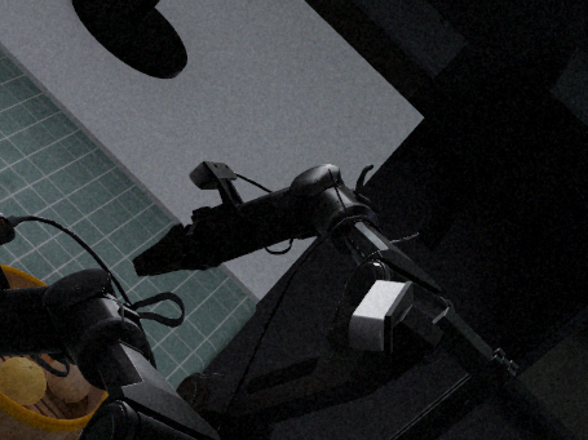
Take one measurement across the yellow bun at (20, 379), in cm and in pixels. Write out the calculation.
Physical span ≈ 5.4 cm
Edges: (0, 367), (43, 393)
Span in the image = √((43 − 0)² + (393 − 367)²) = 50 px
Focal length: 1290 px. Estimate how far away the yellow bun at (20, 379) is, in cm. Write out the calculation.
Distance from the camera = focal length × physical span / span in the image = 1290 × 5.4 / 50 = 139.3 cm
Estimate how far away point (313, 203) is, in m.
1.399
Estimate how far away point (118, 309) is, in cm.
100.3
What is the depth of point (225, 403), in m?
1.356
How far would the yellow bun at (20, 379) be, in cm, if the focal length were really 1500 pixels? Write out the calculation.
Distance from the camera = focal length × physical span / span in the image = 1500 × 5.4 / 50 = 162.0 cm
